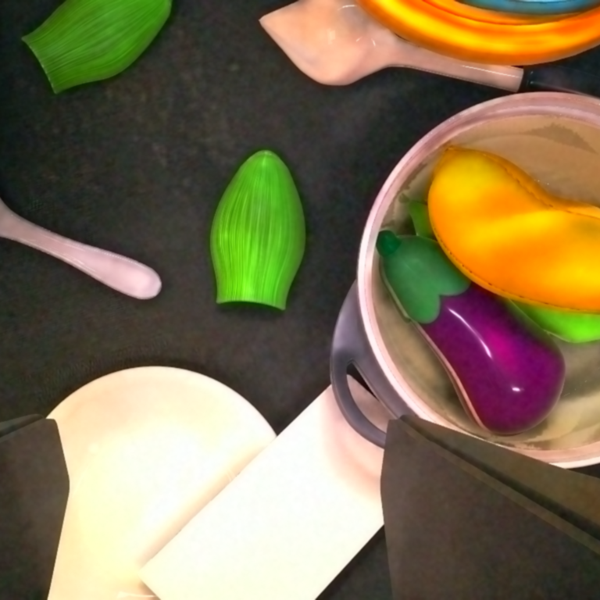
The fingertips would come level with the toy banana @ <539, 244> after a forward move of 14.8 cm.
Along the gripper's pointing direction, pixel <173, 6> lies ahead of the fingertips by 27.1 cm.
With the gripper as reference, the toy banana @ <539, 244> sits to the right.
